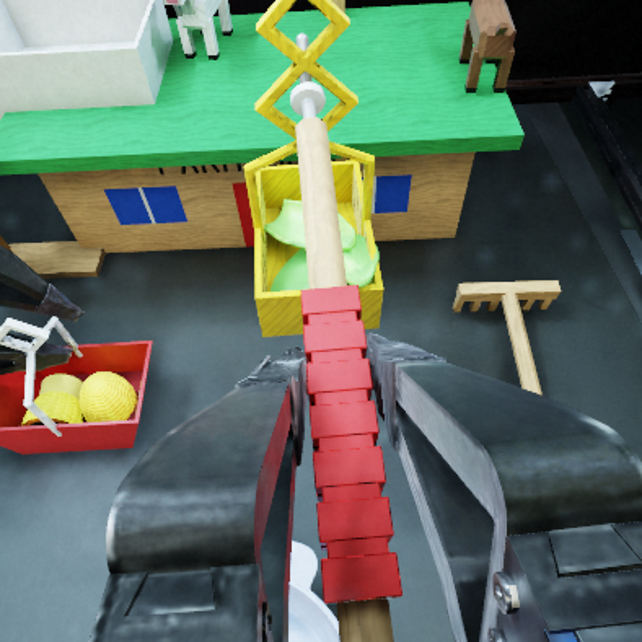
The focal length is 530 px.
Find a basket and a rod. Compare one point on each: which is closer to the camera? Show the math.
Basket: pixel (274, 193), depth ~ 30.8 cm
Rod: pixel (333, 313), depth ~ 14.2 cm
Comparison: 14.2 < 30.8
Closer to the camera: rod
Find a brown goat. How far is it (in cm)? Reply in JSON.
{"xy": [484, 17], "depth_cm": 34.0}
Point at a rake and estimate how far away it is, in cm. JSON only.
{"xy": [478, 290], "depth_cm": 41.0}
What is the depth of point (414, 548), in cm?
33.2
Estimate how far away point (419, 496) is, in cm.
11.2
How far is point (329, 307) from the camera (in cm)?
14.3
